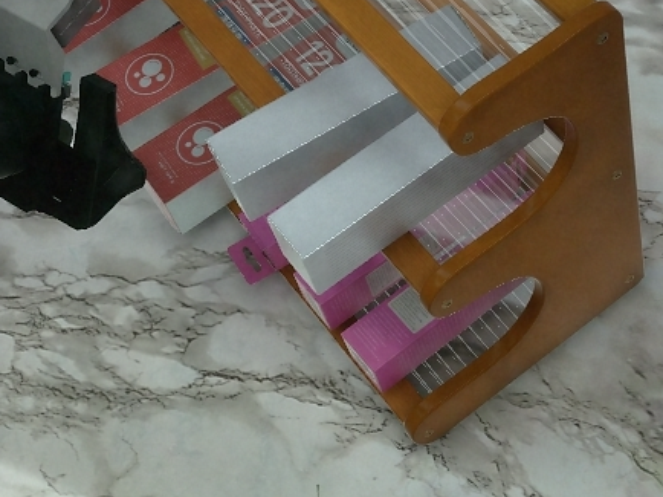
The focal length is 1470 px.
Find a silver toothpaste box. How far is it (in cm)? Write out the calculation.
Location: (321, 225)
Edge pixels: (378, 139), (432, 213)
Size in pixels = √((432 − 378)² + (213 − 139)²) = 92 px
True size ≈ 5.5 cm
Distance from the camera = focal length × true size ÷ size in pixels = 1470 × 5.5 ÷ 92 = 87.9 cm
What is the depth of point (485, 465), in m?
0.955
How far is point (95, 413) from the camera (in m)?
1.026
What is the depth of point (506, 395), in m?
0.976
